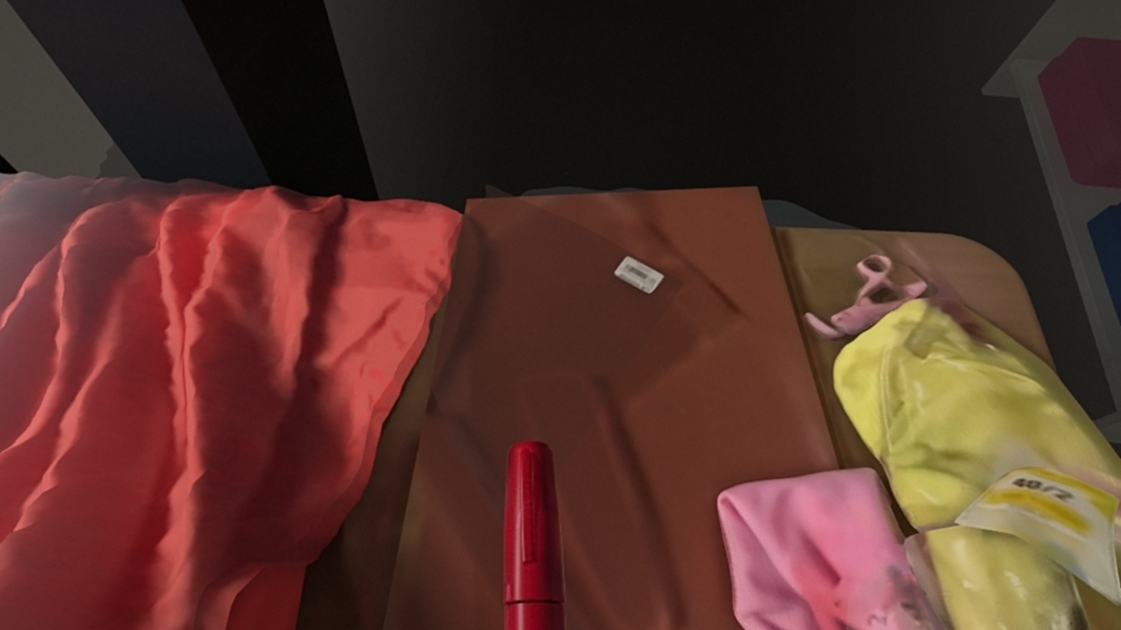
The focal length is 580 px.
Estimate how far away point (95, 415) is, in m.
0.257
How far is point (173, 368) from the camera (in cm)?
29.1
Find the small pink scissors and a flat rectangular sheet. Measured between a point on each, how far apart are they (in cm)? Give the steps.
Small pink scissors: at (895, 272), depth ≈ 34.1 cm
Flat rectangular sheet: at (539, 270), depth ≈ 34.5 cm
Offset in the image plane ≈ 20.9 cm
Depth offset = 34.5 - 34.1 = 0.4 cm
Total distance = sqrt(offset in the image plane^2 + depth offset^2) = sqrt(20.9^2 + 0.4^2) = 20.9 cm
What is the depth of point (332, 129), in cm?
52.3
